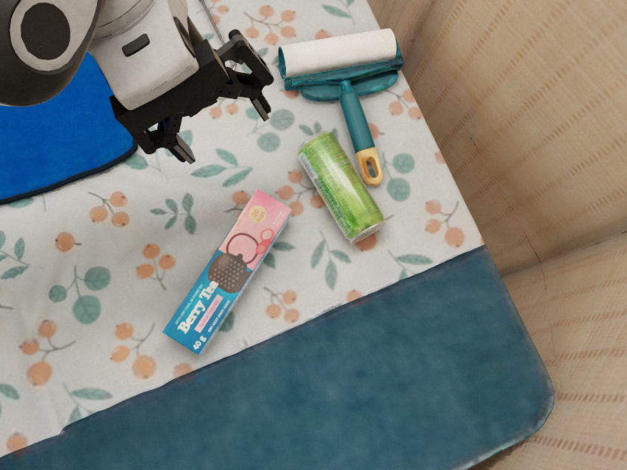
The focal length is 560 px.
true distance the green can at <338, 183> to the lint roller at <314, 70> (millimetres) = 179
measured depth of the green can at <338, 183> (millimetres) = 706
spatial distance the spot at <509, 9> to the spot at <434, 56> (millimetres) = 210
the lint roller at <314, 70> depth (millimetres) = 772
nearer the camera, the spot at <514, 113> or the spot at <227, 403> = spot at <227, 403>
